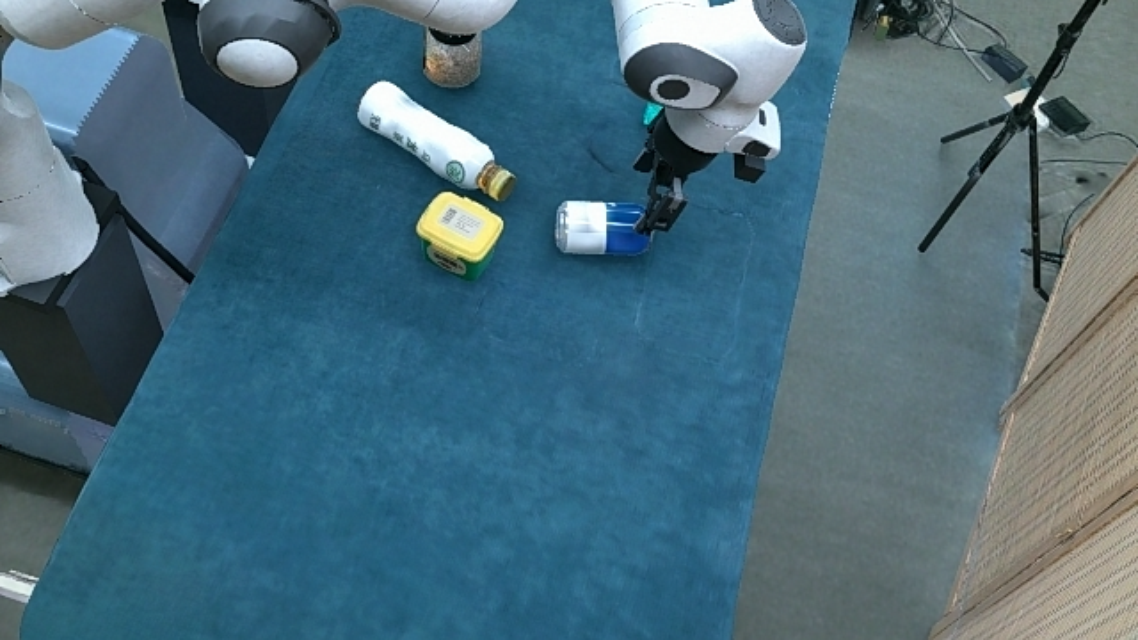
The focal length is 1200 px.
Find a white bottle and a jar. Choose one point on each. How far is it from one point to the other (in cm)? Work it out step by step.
White bottle: pixel (447, 150), depth ≈ 149.8 cm
Jar: pixel (459, 70), depth ≈ 157.3 cm
Difference in the image plane ≈ 11.5 cm
Depth difference = 157.3 - 149.8 = 7.5 cm
Total distance = √(difference in the image plane² + depth difference²) = √(11.5² + 7.5²) = 13.7 cm
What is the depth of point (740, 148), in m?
1.30
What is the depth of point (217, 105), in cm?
185.0
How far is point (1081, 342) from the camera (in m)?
2.04
